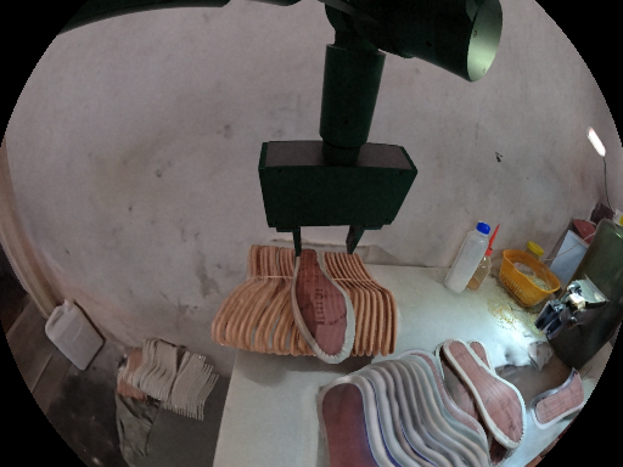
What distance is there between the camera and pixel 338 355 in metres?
0.232

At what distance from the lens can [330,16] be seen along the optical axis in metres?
0.092

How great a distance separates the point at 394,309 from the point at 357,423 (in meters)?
0.164

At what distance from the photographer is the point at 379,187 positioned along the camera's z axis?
210 millimetres

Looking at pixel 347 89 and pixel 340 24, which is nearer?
pixel 340 24

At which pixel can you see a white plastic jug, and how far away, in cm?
(85, 344), 64.8 cm

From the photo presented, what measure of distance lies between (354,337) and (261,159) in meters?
0.234

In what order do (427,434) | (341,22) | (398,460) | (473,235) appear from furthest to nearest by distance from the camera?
(473,235) > (427,434) > (398,460) > (341,22)

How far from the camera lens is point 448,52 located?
0.201 ft

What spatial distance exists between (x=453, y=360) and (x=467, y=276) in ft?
0.737

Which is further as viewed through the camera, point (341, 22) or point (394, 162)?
point (394, 162)

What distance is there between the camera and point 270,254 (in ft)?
1.373

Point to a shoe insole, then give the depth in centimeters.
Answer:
[364,445], 15.3 centimeters

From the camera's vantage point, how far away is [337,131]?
15.9 centimetres

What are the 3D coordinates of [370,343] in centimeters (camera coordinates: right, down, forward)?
(7.6, 14.2, 25.6)

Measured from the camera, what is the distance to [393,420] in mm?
177

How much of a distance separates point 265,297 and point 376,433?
0.732ft

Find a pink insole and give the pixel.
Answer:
[489, 387]

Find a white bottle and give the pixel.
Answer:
(477, 248)

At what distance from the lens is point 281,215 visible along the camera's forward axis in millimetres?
236

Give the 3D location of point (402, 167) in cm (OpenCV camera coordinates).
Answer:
(8.6, -6.3, 19.3)
